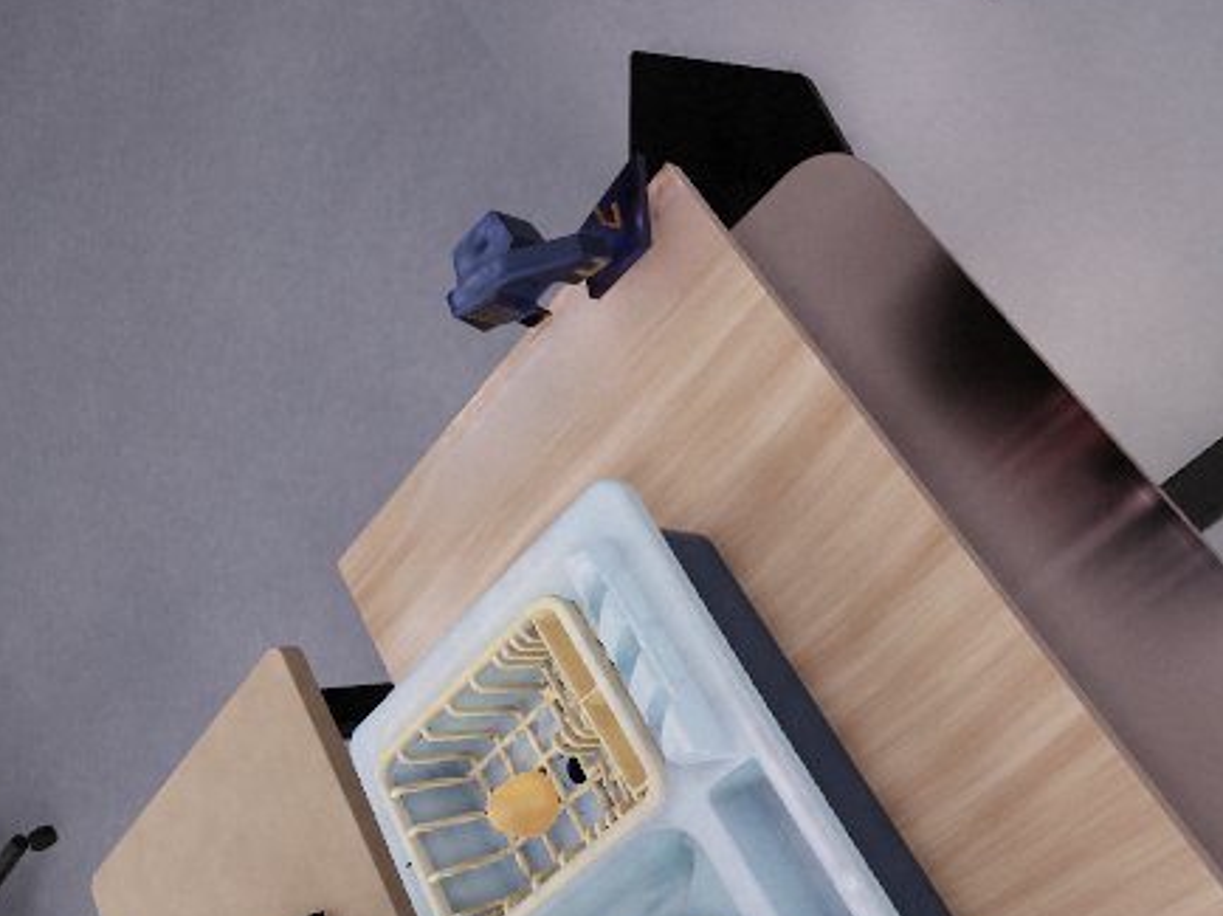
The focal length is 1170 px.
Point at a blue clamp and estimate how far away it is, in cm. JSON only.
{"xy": [497, 249], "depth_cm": 69.2}
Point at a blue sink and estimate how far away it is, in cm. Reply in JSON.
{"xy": [703, 675], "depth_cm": 56.2}
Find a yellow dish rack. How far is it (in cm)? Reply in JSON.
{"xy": [598, 675], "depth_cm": 59.3}
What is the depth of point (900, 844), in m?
0.567
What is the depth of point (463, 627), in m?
0.669
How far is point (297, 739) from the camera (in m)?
0.932
